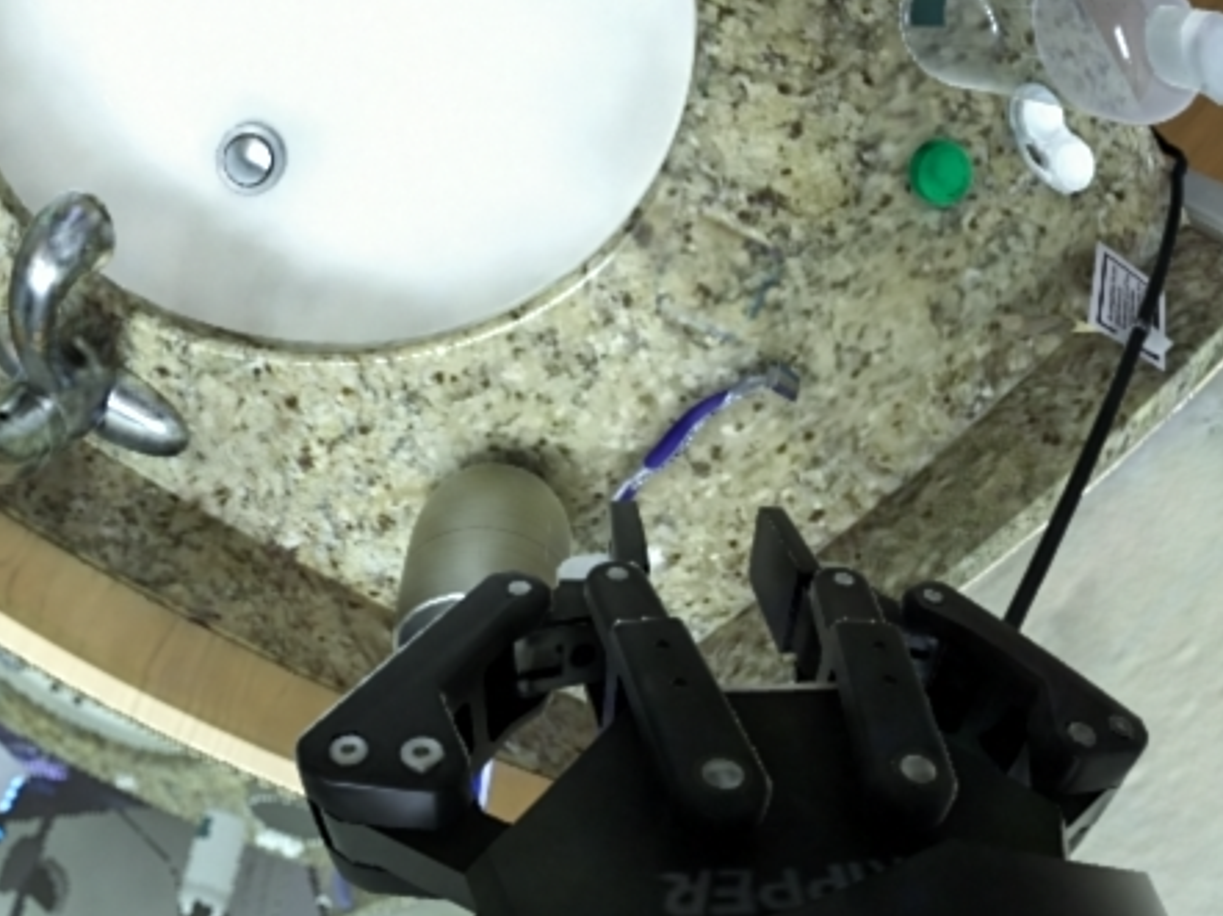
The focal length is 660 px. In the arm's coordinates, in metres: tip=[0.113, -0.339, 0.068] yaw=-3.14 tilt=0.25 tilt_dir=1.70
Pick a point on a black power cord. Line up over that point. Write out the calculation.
Black power cord: at (1127, 294)
Where the gripper would land: (637, 306)
Gap right in the picture ~ 0.248 m
Gap up in the picture ~ 0.059 m
Picture right, in the arm's axes = (cos(yaw), sin(yaw)) = (cos(-3.14), sin(-3.14)) = (-1.000, -0.002)
Picture up, in the arm's axes = (-sin(yaw), cos(yaw)) = (0.002, -1.000)
Move = gap right * picture right + gap up * picture up = 0.248 * (-1.000, -0.002) + 0.059 * (0.002, -1.000) = (-0.248, -0.059) m
Target = tip + move = (0.113, -0.339) + (-0.248, -0.059) = (-0.135, -0.398) m
Length of the move = sqrt((-0.248)**2 + (-0.059)**2) = 0.255 m
Already lined up (within 0.02 m)? 0.255 >= 0.02, so no
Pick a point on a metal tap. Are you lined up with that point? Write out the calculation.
Metal tap: at (78, 386)
Where the gripper would land: (637, 306)
Gap right in the picture ~ -0.290 m
Gap up in the picture ~ -0.011 m
Picture right, in the arm's axes = (cos(yaw), sin(yaw)) = (cos(-3.14), sin(-3.14)) = (-1.000, -0.002)
Picture up, in the arm's axes = (-sin(yaw), cos(yaw)) = (0.002, -1.000)
Move = gap right * picture right + gap up * picture up = -0.290 * (-1.000, -0.002) + (-0.011) * (0.002, -1.000) = (0.290, 0.012) m
Target = tip + move = (0.113, -0.339) + (0.290, 0.012) = (0.403, -0.327) m
Length of the move = sqrt(0.290**2 + 0.012**2) = 0.290 m
Lined up (within 0.02 m)? 0.290 >= 0.02, so no
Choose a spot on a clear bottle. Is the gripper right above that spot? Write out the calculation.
Clear bottle: at (1044, 23)
Where the gripper would land: (637, 306)
Gap right in the picture ~ 0.105 m
Gap up in the picture ~ 0.153 m
Picture right, in the arm's axes = (cos(yaw), sin(yaw)) = (cos(-3.14), sin(-3.14)) = (-1.000, -0.002)
Picture up, in the arm's axes = (-sin(yaw), cos(yaw)) = (0.002, -1.000)
Move = gap right * picture right + gap up * picture up = 0.105 * (-1.000, -0.002) + 0.153 * (0.002, -1.000) = (-0.105, -0.153) m
Target = tip + move = (0.113, -0.339) + (-0.105, -0.153) = (0.008, -0.492) m
Length of the move = sqrt((-0.105)**2 + (-0.153)**2) = 0.186 m
Lined up (within 0.02 m)? 0.186 >= 0.02, so no
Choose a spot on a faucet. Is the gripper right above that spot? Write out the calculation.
Faucet: at (29, 435)
Where the gripper would land: (637, 306)
Gap right in the picture ~ -0.291 m
Gap up in the picture ~ -0.012 m
Picture right, in the arm's axes = (cos(yaw), sin(yaw)) = (cos(-3.14), sin(-3.14)) = (-1.000, -0.002)
Picture up, in the arm's axes = (-sin(yaw), cos(yaw)) = (0.002, -1.000)
Move = gap right * picture right + gap up * picture up = -0.291 * (-1.000, -0.002) + (-0.012) * (0.002, -1.000) = (0.291, 0.013) m
Target = tip + move = (0.113, -0.339) + (0.291, 0.013) = (0.404, -0.326) m
Length of the move = sqrt(0.291**2 + 0.013**2) = 0.291 m
Lined up (within 0.02 m)? 0.291 >= 0.02, so no
